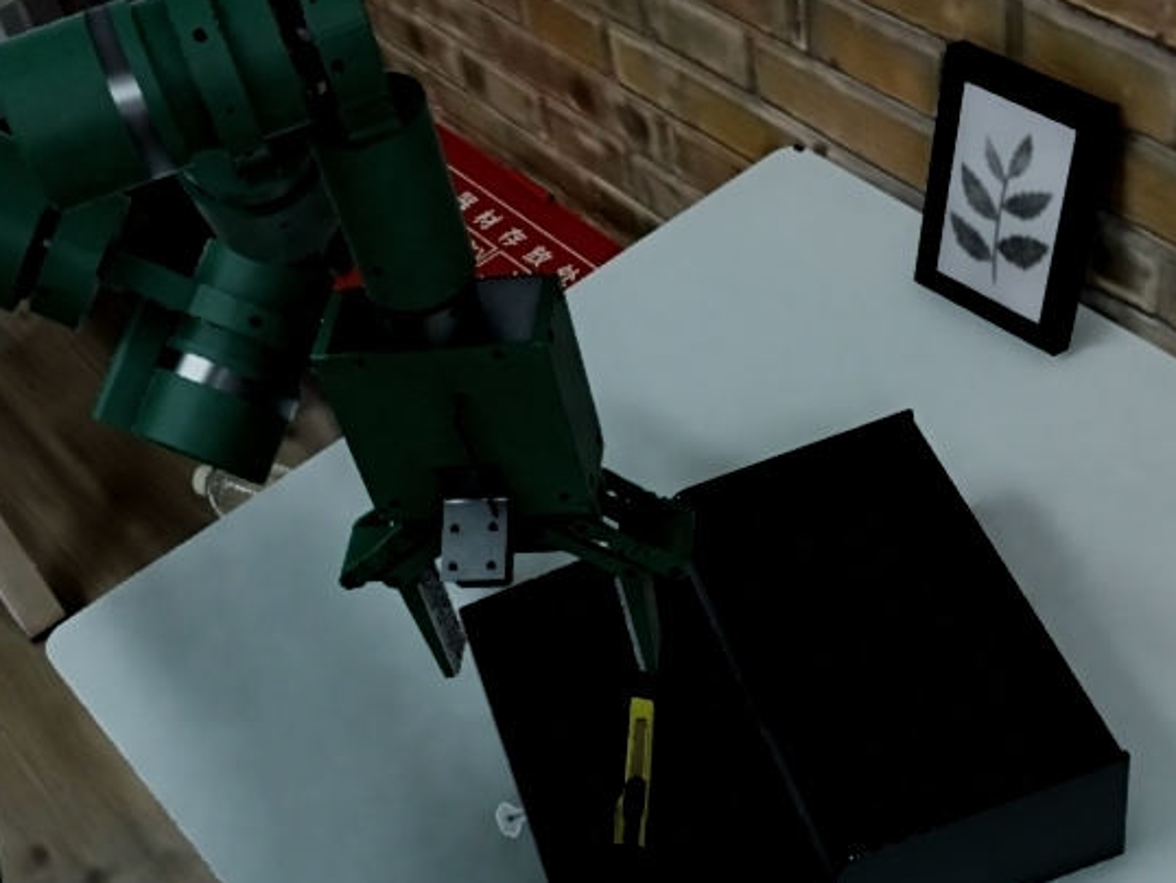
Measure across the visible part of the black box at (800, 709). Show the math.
Real size ≈ 28.2 cm
Opposite edges: (498, 822), (1040, 620)
Size in the image = sqrt((1040 - 498)^2 + (822 - 620)^2) = 578 px
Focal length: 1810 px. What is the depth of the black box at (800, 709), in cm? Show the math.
Depth = focal length * real size / size in the image = 1810 * 28.2 / 578 = 88.3 cm
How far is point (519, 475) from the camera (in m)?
0.720
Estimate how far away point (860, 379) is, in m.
1.094
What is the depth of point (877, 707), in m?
0.856
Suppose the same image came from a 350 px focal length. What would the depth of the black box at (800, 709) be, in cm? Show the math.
Depth = focal length * real size / size in the image = 350 * 28.2 / 578 = 17.1 cm
